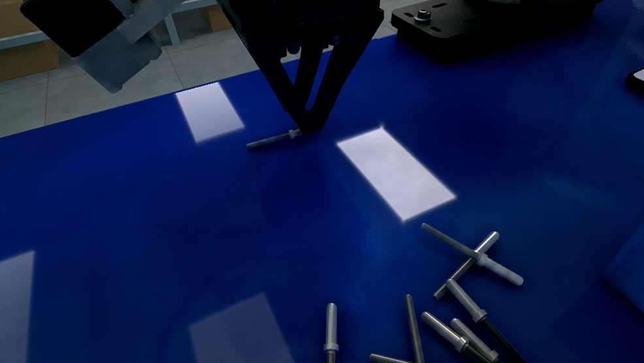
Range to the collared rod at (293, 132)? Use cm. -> 24.3 centimetres.
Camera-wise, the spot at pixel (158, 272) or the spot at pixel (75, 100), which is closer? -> The spot at pixel (158, 272).
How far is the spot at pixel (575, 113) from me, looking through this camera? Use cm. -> 25.4 centimetres.
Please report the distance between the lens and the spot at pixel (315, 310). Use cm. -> 16.1 centimetres.
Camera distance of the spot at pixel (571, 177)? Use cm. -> 21.2 centimetres.
